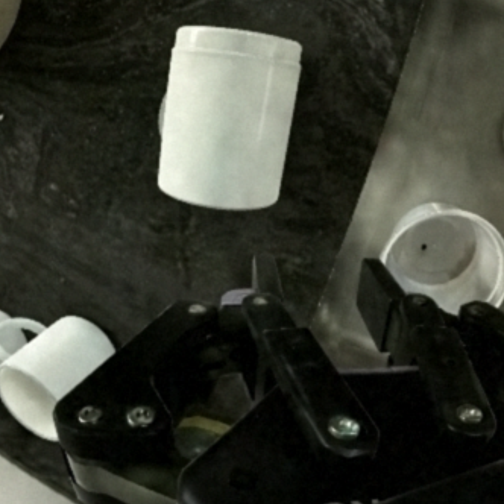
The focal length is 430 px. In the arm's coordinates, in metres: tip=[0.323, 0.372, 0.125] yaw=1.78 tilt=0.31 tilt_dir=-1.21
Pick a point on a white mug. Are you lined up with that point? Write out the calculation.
White mug: at (220, 110)
Going straight down, the gripper lands at: (337, 205)
Offset right in the image ~ -0.055 m
Offset up in the image ~ 0.059 m
Image right, in the arm's axes = (cos(yaw), sin(yaw)) = (cos(1.78), sin(1.78)) = (-0.208, 0.978)
Image up, in the arm's axes = (-sin(yaw), cos(yaw)) = (-0.978, -0.208)
Move = offset right * image right + offset up * image up = -0.055 * (-0.208, 0.978) + 0.059 * (-0.978, -0.208) = (-0.046, -0.066) m
Goal = tip + move = (0.323, 0.372) + (-0.046, -0.066) = (0.277, 0.306) m
Distance to move = sqrt((-0.046)**2 + (-0.066)**2) = 0.080 m
Lined up (within 0.02 m)? 0.080 >= 0.02, so no
